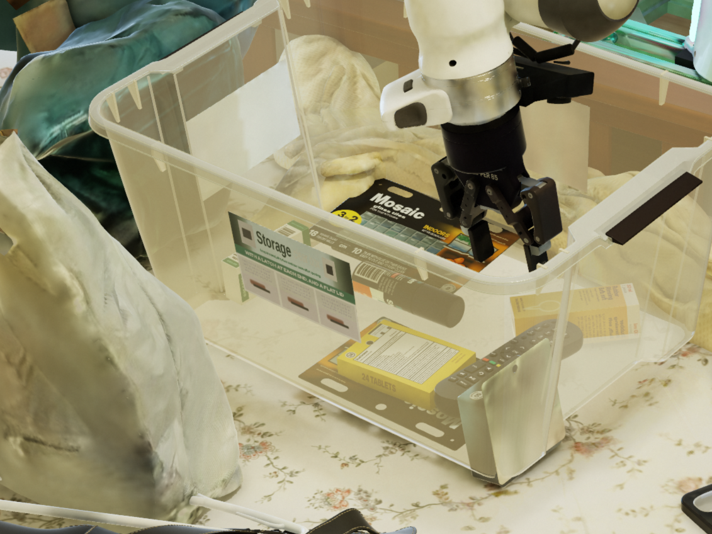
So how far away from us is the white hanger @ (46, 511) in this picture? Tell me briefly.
It's 2.33 m away.
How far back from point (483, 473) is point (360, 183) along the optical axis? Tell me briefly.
It's 0.39 m deeper.
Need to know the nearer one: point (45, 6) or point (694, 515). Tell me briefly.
Point (694, 515) is closest.
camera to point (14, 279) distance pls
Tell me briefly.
Point (14, 279) sits about 2.27 m away.
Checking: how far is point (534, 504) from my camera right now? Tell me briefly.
Point (534, 504) sits about 2.41 m away.
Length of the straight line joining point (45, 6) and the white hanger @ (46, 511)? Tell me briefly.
Estimated: 0.62 m.
